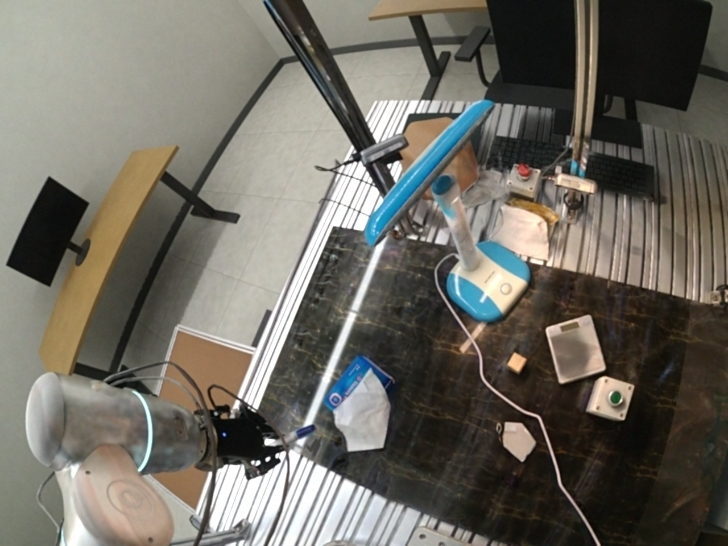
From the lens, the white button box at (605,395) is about 0.53 meters away.
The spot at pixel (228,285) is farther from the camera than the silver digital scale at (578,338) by 1.54 meters.
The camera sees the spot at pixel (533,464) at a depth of 0.60 meters.
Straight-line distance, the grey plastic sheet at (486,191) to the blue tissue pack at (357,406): 0.60 meters.
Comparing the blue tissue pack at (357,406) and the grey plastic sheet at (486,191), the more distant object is the grey plastic sheet.
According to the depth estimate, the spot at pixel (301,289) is 1.00 meters from the camera.
